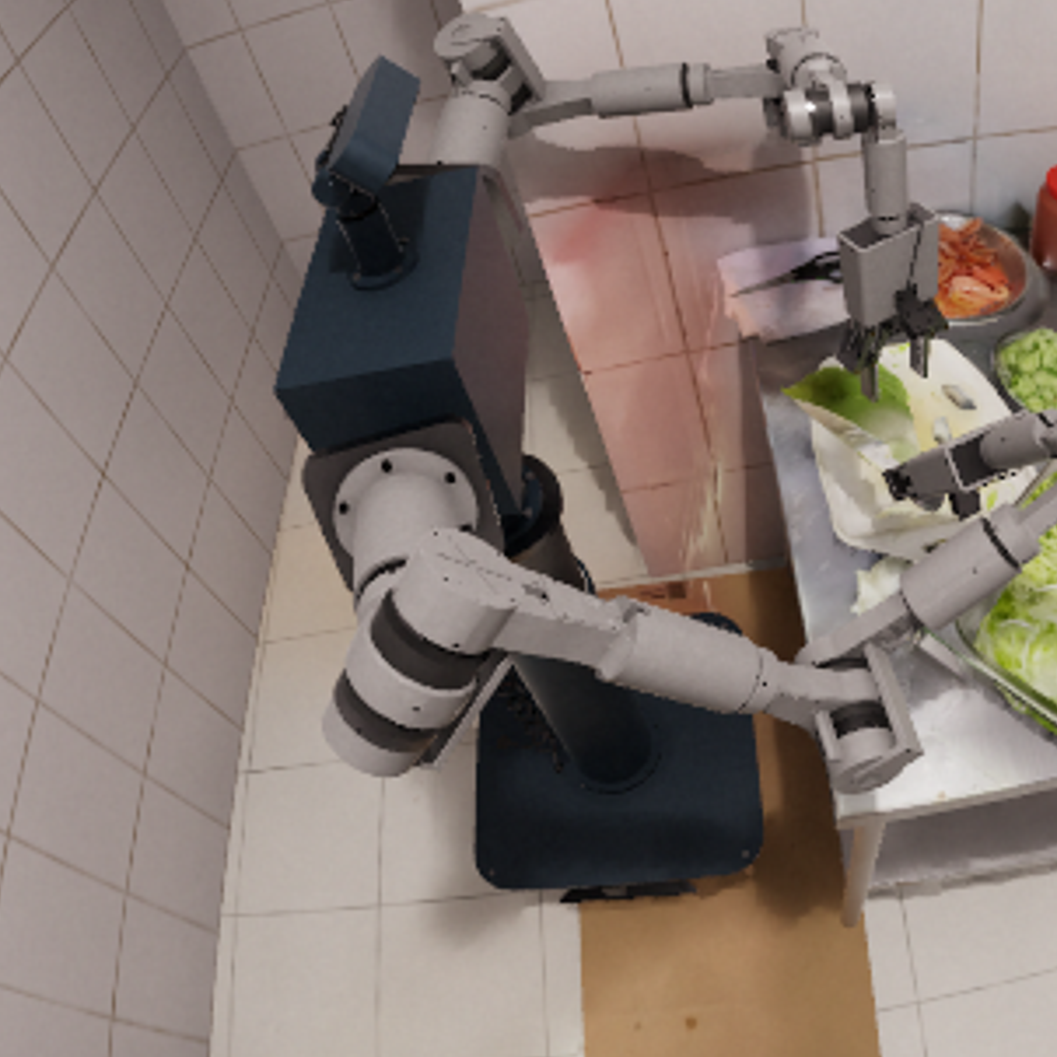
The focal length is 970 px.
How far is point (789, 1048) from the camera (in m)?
1.629
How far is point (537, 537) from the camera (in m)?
1.096
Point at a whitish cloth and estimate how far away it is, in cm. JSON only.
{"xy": [806, 313], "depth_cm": 140.8}
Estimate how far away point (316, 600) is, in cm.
236.8
